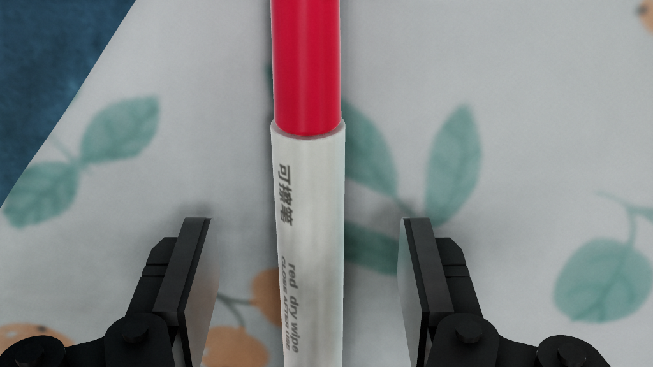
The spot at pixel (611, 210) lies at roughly 17.9cm from the camera.
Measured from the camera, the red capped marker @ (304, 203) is 15.5cm away.
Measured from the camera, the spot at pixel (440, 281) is 14.2cm away.
